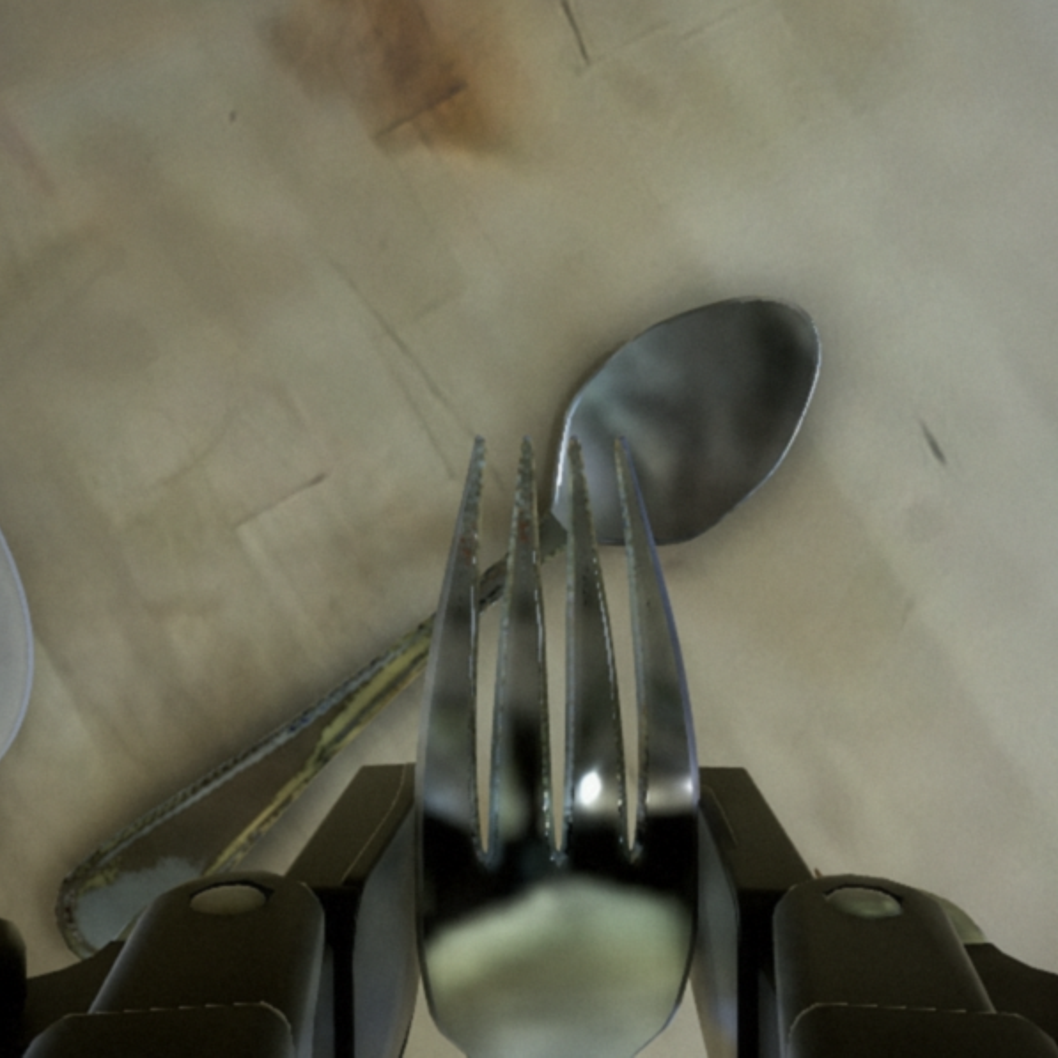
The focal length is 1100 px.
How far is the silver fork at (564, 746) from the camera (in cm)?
10.2
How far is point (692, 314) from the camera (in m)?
0.226
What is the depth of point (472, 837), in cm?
10.2
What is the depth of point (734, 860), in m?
0.089
